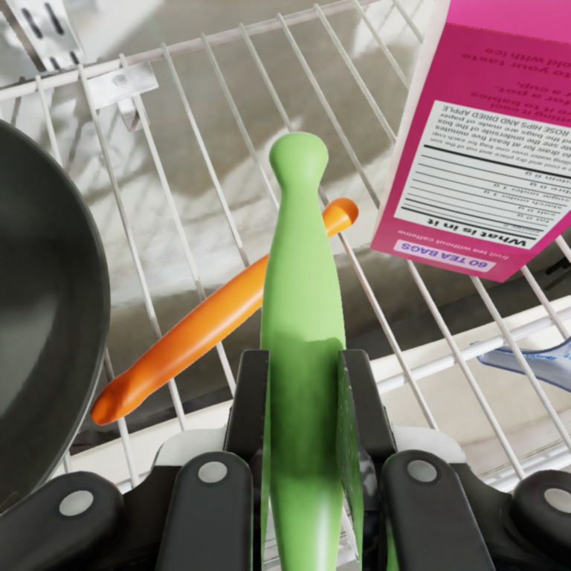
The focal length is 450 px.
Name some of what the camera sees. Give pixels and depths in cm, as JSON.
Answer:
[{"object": "orange utensil", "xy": [217, 305], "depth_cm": 20.0}]

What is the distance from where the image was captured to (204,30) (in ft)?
1.030

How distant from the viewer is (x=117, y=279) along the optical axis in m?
0.571

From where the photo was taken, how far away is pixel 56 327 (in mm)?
205

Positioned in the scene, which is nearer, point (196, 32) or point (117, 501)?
point (117, 501)

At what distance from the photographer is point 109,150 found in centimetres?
37.9

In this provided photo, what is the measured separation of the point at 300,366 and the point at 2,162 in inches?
6.98

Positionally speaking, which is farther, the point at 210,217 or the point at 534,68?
the point at 210,217

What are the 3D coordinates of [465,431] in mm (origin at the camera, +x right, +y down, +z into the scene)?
(161, 130, 400)

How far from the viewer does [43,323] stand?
0.675 feet

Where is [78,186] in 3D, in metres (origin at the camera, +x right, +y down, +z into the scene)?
(-0.185, -0.088, 0.403)

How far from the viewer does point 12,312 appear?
0.206m

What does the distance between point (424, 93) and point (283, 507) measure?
119 millimetres

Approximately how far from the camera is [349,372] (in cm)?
9.9

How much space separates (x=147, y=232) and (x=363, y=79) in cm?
27.6

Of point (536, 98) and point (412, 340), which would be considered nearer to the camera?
point (536, 98)

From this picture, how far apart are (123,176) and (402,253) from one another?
29.5cm

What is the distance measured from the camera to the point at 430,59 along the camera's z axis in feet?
0.407
